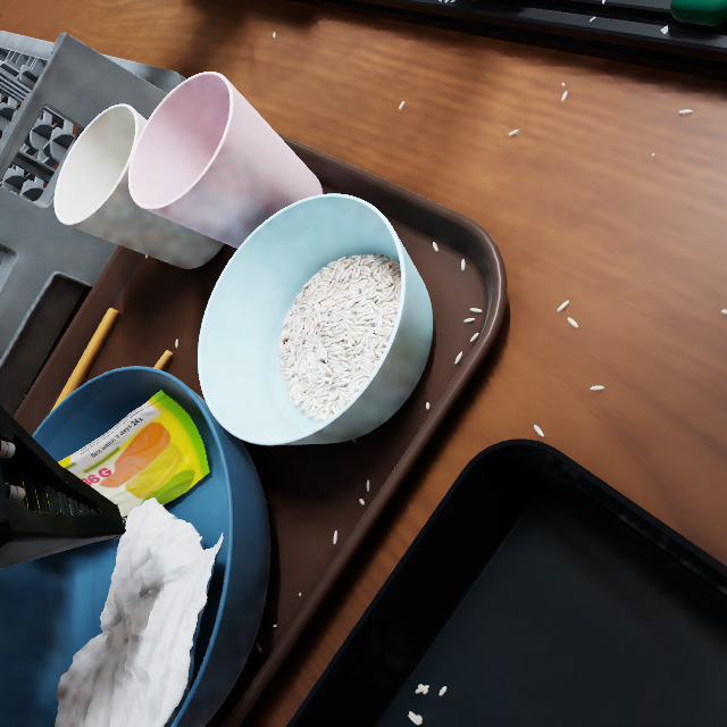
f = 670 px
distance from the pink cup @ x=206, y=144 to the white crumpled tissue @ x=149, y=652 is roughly 10.3 inches
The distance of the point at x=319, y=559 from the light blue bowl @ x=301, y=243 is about 6.1 inches.
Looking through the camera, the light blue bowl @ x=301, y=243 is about 13.3 inches away.
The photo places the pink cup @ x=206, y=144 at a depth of 14.6 inches.
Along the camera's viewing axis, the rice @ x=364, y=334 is 12.4 inches out.
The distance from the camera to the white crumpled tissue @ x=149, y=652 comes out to 11.4 inches.
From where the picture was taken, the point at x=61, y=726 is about 12.3 inches away.
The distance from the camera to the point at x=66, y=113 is 17.5 inches.
